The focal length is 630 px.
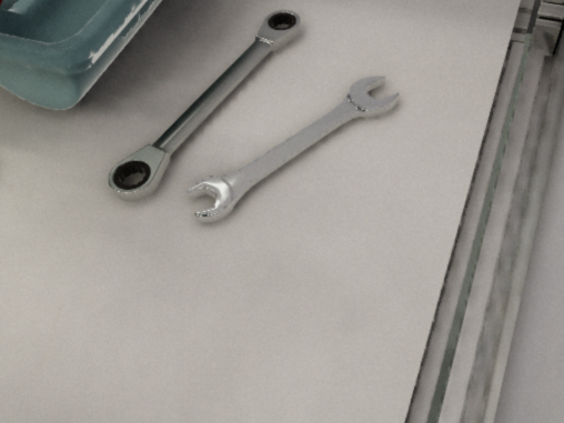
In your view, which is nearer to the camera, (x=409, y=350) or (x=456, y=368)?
(x=409, y=350)

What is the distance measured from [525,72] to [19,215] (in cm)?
44.2

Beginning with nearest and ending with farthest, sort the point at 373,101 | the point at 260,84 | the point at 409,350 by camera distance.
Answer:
the point at 409,350
the point at 373,101
the point at 260,84

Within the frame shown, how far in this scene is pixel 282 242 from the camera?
0.430 m

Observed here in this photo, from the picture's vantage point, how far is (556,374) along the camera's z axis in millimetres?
235

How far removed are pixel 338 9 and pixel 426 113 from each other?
153 millimetres

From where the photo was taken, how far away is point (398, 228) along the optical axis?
429 millimetres

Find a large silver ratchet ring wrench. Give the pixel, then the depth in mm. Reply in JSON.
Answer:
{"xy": [154, 153], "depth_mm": 476}

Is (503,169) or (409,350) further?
(503,169)

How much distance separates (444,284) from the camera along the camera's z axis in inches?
16.88

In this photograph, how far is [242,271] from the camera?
0.419 m

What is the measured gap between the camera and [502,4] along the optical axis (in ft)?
1.847

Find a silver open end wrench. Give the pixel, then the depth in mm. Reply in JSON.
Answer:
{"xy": [234, 187], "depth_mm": 454}

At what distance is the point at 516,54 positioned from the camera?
21.61 inches

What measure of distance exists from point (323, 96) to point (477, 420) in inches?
10.65

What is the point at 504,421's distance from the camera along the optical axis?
337 mm

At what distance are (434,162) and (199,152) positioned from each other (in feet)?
0.582

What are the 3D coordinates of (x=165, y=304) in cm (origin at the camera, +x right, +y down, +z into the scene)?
(-7.5, 6.1, 40.9)

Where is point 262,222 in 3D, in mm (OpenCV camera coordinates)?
(-14, 8, 442)
